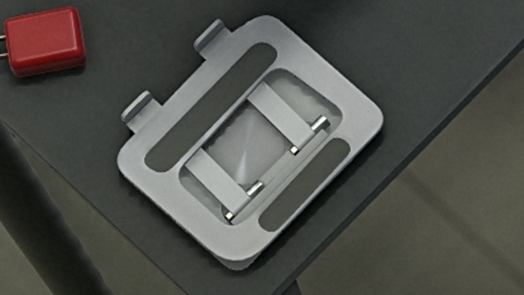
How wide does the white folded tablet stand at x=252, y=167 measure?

approx. 0.14 m

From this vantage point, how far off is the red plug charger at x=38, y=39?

approx. 1.82 m

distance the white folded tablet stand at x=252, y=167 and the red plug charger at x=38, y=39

approx. 0.16 m

